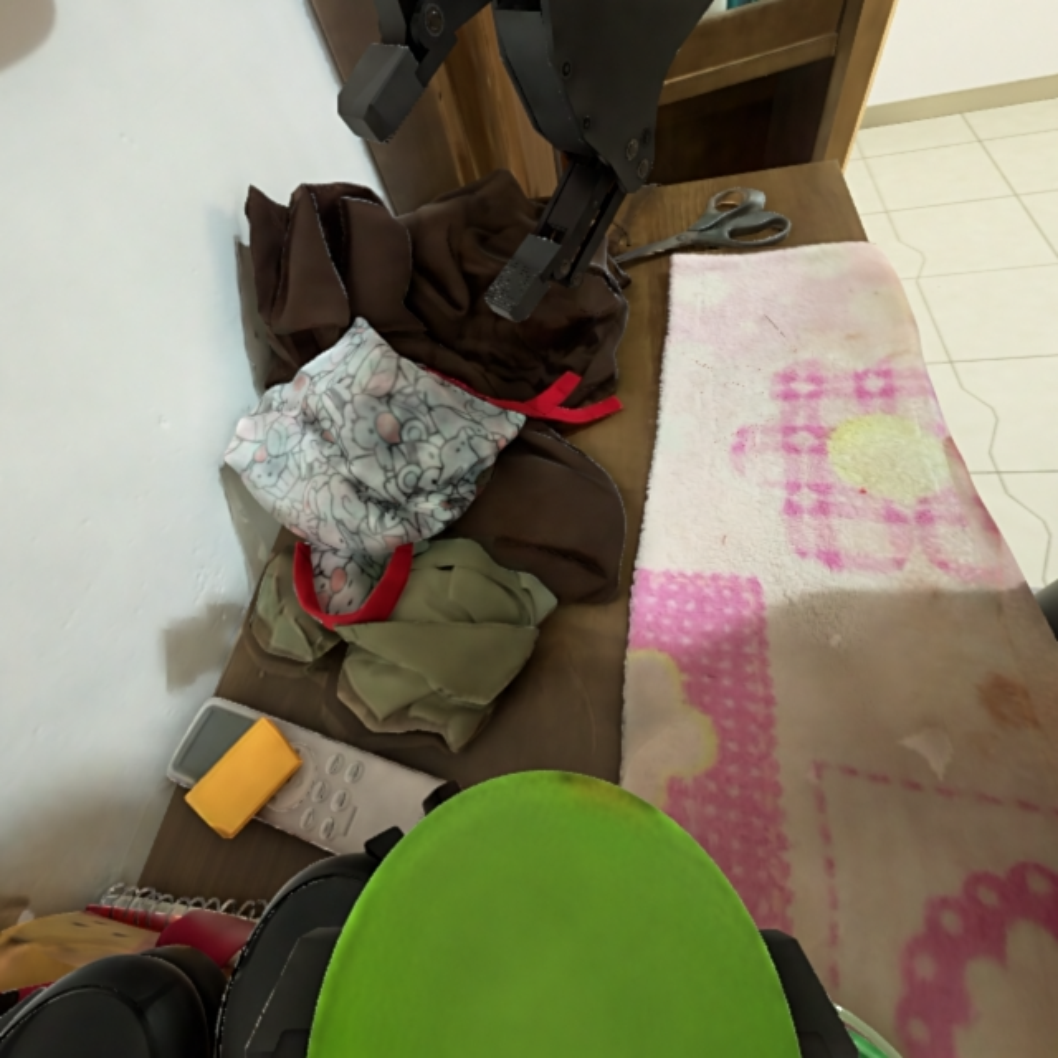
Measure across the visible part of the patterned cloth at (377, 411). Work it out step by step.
Actual size ≈ 13.1 cm
Edge pixels: (324, 352), (466, 509)
Size in the image = √((466 − 324)² + (509 − 352)²) = 212 px
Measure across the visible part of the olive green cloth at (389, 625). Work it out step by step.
Actual size ≈ 10.7 cm
Edge pixels: (344, 704), (440, 540)
Size in the image = √((440 − 344)² + (704 − 540)²) = 190 px
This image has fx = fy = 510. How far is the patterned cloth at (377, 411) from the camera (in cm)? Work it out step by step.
Distance = focal length × actual size ÷ size in the image = 510 × 13.1 ÷ 212 = 31.5 cm
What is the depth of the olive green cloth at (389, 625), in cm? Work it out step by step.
Distance = focal length × actual size ÷ size in the image = 510 × 10.7 ÷ 190 = 28.7 cm
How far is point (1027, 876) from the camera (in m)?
0.198
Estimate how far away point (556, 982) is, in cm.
7.2
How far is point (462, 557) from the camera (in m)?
0.298
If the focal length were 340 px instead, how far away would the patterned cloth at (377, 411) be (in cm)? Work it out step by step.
Distance = focal length × actual size ÷ size in the image = 340 × 13.1 ÷ 212 = 21.0 cm
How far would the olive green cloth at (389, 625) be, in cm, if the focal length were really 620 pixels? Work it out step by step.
Distance = focal length × actual size ÷ size in the image = 620 × 10.7 ÷ 190 = 34.9 cm
